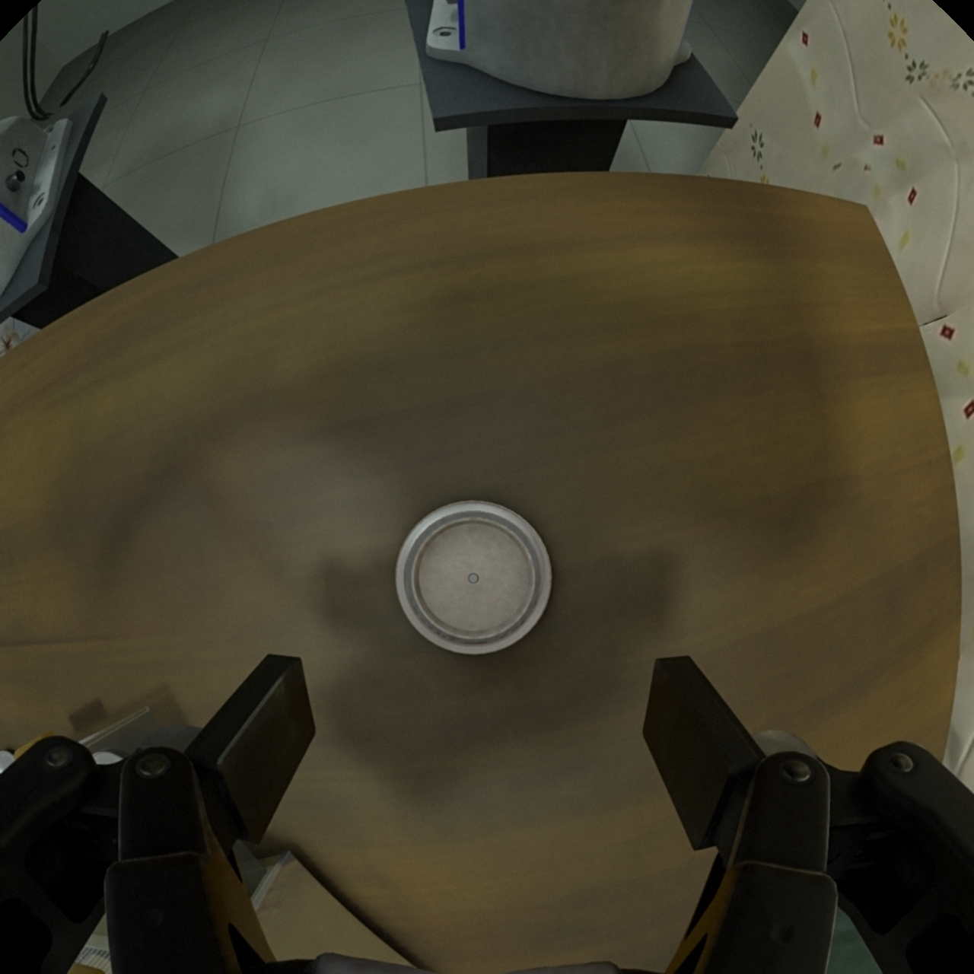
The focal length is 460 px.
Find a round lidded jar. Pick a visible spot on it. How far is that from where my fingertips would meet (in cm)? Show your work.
Where the fingertips would meet: at (477, 677), depth ≈ 10.0 cm
Round lidded jar: at (484, 558), depth ≈ 17.2 cm
Ahead = object depth - fingertip depth = 17.2 - 10.0 = 7.2 cm
Right of the fingertips ≈ 0.1 cm
Down from the fingertips ≈ -1.7 cm
Distance = √(ahead² + right² + down²) = √(7.2² + 0.1² + (-1.7)²) = 7.4 cm
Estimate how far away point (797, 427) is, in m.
0.193
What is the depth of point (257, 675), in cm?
7.8
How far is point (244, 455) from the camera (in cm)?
19.0
